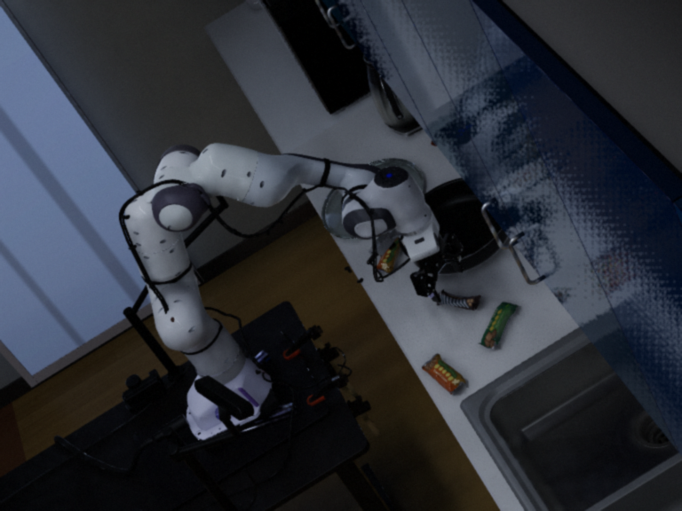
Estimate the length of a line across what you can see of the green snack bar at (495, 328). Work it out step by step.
True size ~ 11.5 cm
Endpoints: (486, 347), (509, 302)
Size in the image = sqrt((509 - 486)**2 + (347 - 302)**2) = 51 px
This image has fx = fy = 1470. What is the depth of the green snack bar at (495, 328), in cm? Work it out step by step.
Depth = focal length * true size / size in the image = 1470 * 11.5 / 51 = 331.5 cm
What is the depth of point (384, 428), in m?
4.34
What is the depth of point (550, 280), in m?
2.32
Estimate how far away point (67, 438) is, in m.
3.73
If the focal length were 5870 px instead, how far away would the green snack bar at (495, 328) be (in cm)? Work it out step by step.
Depth = focal length * true size / size in the image = 5870 * 11.5 / 51 = 1323.6 cm
